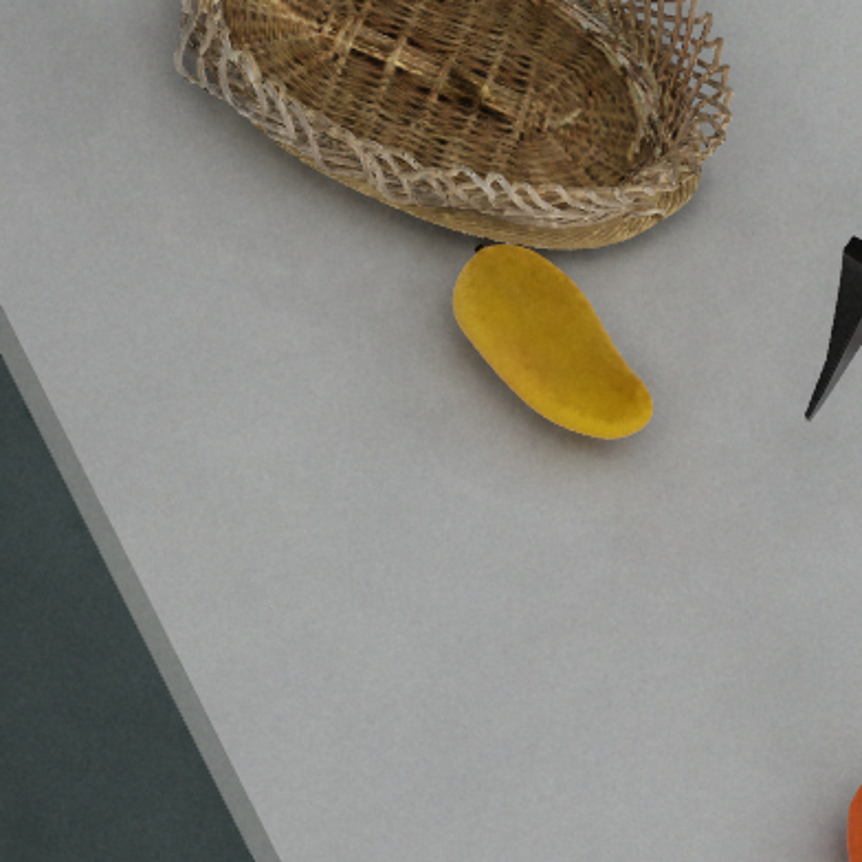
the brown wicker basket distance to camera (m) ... 3.1
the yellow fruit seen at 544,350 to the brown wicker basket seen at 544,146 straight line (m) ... 0.2
